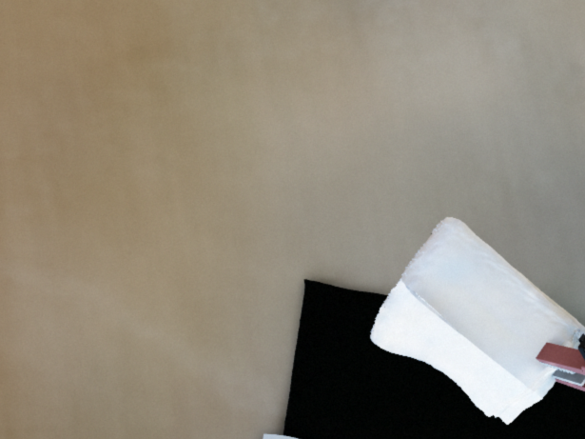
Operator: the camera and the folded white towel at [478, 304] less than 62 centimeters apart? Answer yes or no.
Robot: no
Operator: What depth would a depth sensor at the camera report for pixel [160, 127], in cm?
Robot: It's 154 centimeters away.
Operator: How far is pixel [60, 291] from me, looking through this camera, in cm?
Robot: Looks like 146 centimeters.
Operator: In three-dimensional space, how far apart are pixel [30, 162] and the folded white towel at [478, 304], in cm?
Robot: It's about 49 centimeters.
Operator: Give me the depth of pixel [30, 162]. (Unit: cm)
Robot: Around 151 centimeters.
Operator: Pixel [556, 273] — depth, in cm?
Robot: Pixel [556, 273] sits about 154 centimeters away.
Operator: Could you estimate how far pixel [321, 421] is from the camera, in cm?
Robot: About 145 centimeters from the camera.
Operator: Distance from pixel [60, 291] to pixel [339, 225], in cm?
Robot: Best guess: 29 centimeters.
